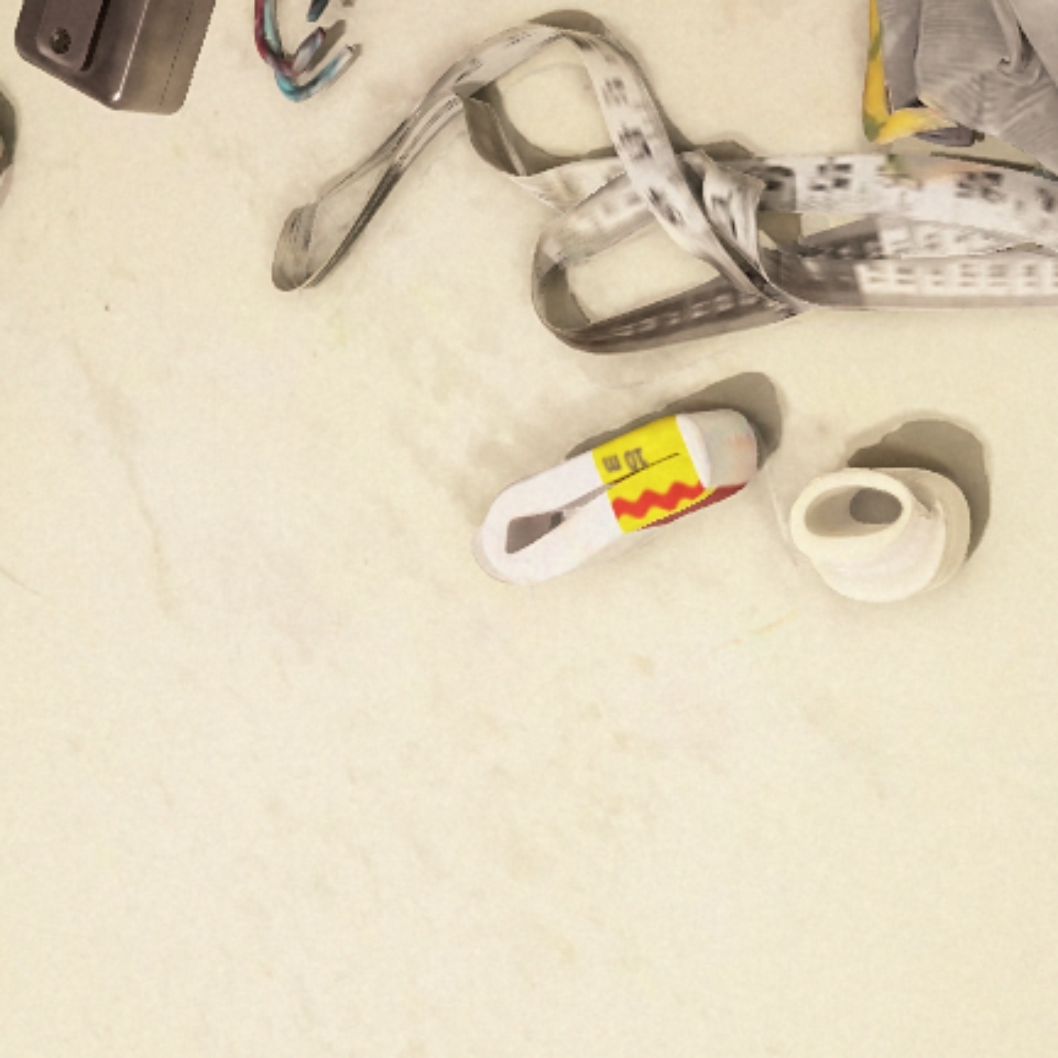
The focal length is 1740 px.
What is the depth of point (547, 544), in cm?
61.5
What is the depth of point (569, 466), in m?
0.608
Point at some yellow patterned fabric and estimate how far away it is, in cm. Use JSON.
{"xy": [912, 121], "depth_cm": 55.8}
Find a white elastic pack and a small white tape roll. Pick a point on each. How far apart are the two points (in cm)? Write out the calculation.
White elastic pack: pixel (596, 505), depth ~ 60.4 cm
Small white tape roll: pixel (900, 549), depth ~ 55.8 cm
Offset across the image ~ 10.0 cm
Depth offset = 60.4 - 55.8 = 4.6 cm
Distance = sqrt(offset across the image**2 + depth offset**2) = sqrt(10.0**2 + 4.6**2) = 11.0 cm
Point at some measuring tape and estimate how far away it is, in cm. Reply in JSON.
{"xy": [941, 243], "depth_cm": 57.5}
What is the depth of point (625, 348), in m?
0.625
